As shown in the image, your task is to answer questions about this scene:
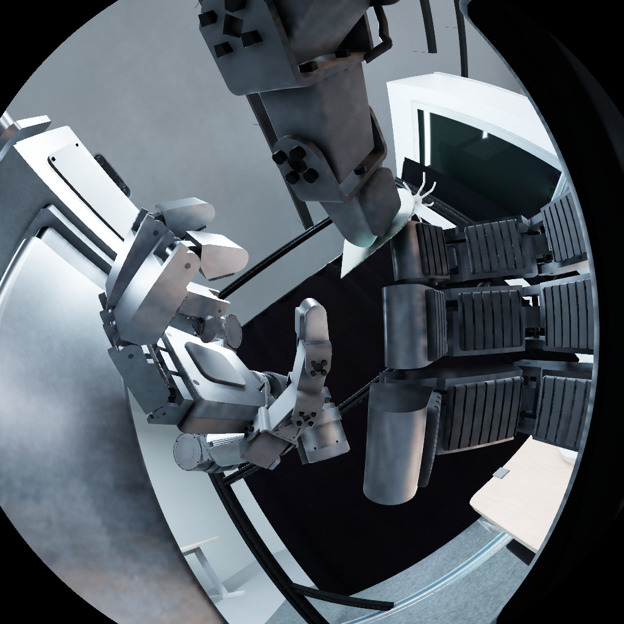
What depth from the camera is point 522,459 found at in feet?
0.84

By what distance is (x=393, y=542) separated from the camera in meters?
0.95

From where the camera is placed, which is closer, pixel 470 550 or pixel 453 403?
pixel 453 403

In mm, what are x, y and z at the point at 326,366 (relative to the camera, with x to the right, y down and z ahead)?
(9, 36, 162)

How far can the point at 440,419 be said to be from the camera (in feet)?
0.21

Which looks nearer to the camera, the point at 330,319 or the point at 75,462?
the point at 75,462

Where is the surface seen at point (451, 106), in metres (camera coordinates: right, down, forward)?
(0.901, -1.321, 1.071)

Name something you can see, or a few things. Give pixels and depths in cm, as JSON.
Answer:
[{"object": "white hook stand", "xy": [426, 212], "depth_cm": 32.4}]

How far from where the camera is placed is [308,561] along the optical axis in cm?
99.4

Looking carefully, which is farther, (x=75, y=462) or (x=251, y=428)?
(x=251, y=428)

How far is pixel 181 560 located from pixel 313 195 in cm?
20.5

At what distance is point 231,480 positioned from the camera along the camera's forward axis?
0.99 metres

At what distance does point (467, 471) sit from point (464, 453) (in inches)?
4.32

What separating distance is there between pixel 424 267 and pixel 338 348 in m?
1.57

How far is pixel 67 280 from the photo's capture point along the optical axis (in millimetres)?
149

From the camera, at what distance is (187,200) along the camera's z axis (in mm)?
123

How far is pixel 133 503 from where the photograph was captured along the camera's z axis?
0.310ft

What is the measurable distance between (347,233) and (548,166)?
5.446 ft
